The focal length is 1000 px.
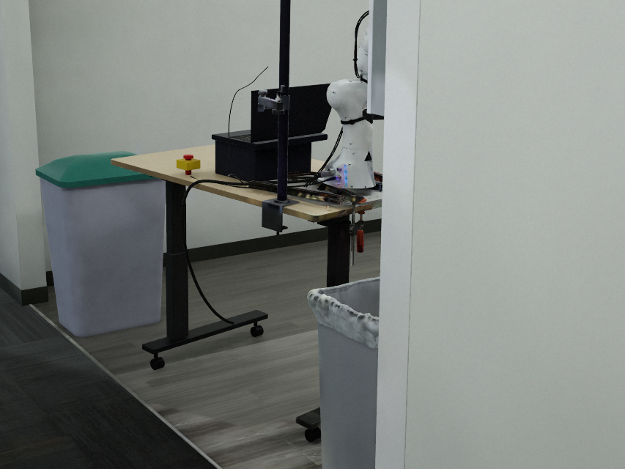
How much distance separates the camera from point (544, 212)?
6.532 feet

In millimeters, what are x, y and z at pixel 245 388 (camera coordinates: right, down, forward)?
(-279, 636, 4131)

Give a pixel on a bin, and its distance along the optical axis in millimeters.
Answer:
(119, 207), 4609 millimeters

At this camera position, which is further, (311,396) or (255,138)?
(311,396)

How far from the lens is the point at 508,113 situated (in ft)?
6.687

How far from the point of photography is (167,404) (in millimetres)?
3969

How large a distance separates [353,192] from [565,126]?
178.5 centimetres

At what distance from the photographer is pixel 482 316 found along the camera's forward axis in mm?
2189

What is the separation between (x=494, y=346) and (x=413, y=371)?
0.315 metres

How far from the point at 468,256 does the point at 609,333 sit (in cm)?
40.6

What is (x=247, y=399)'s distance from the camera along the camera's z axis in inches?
158.47

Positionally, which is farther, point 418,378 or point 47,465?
point 47,465

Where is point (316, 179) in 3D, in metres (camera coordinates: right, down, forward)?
(0.017, -0.206, 3.748)

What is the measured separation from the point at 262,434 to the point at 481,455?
1.591 meters

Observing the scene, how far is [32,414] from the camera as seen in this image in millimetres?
3878

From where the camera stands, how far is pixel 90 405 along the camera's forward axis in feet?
12.983

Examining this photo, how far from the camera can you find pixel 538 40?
1.940 metres

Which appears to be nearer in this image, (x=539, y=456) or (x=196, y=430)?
(x=539, y=456)
